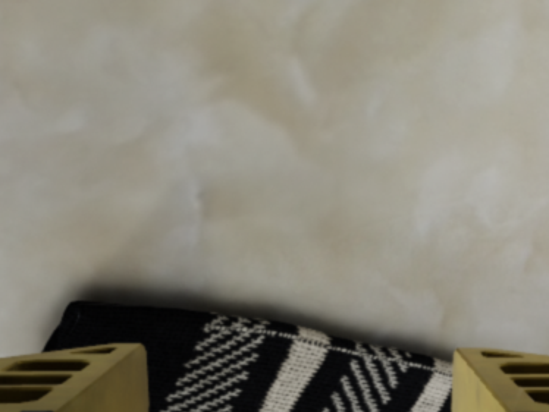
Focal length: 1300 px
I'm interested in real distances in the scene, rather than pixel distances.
- What distance is there between point column 345, row 8 and point column 377, row 348? Tell me briefly.
- Best guess: 10.1 centimeters.
- ok so point column 377, row 348 and point column 345, row 8, which one is further away from the camera in this shot
Answer in a sentence.
- My answer is point column 377, row 348.
- depth of point column 482, row 248 relative to point column 181, row 110, how much more
Tell me briefly.
- Around 5.0 centimeters, I think.
